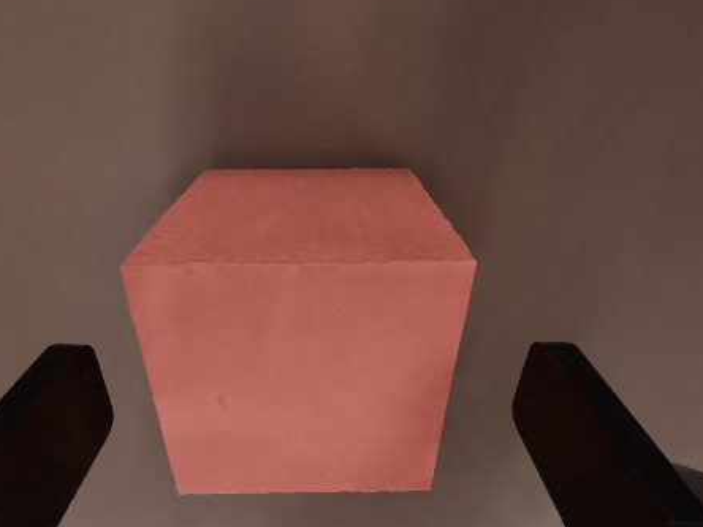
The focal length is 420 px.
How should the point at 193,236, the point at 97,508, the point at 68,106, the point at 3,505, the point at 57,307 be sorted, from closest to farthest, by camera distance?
the point at 3,505 < the point at 193,236 < the point at 68,106 < the point at 57,307 < the point at 97,508

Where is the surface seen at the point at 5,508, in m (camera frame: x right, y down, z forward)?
(-0.050, 0.035, 0.055)

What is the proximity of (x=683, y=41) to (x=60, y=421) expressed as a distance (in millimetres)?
164

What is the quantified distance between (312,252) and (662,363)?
0.16 meters

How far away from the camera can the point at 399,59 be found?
0.363 feet

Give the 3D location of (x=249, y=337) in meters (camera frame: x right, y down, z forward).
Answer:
(-0.019, 0.014, 0.075)

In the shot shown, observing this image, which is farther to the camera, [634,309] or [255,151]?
[634,309]

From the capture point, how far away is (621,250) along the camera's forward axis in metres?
0.14

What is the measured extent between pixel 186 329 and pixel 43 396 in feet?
0.08

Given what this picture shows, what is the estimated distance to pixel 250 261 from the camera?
0.228 feet

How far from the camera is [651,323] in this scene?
0.16 metres

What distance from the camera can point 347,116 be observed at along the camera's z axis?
0.12 m

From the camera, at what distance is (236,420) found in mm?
84

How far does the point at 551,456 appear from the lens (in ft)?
0.25

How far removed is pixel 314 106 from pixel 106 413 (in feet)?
0.29

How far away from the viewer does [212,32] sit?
0.10 m

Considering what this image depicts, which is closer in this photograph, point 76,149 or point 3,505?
point 3,505
